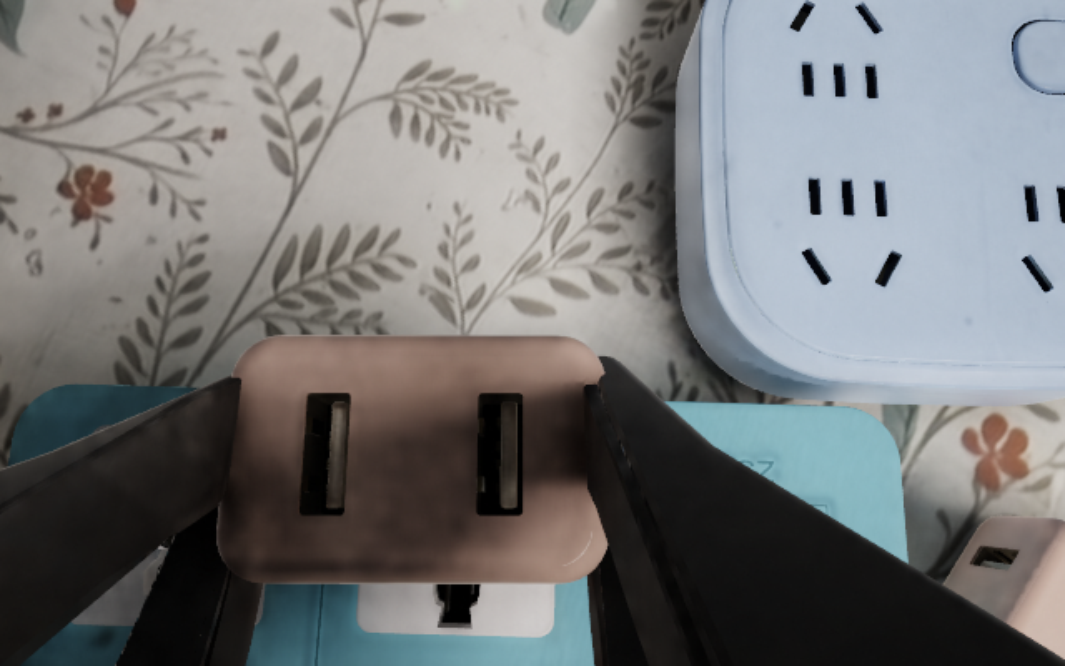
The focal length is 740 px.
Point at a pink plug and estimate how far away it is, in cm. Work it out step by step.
Location: (395, 423)
Endpoints: (411, 335), (411, 584)
Size in the image = 584 - 335 = 249 px
Physical size ≈ 2.6 cm
Depth = focal length · physical size / size in the image = 740 · 2.6 / 249 = 7.7 cm
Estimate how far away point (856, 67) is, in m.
0.149
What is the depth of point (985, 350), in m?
0.137
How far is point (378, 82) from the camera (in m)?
0.181
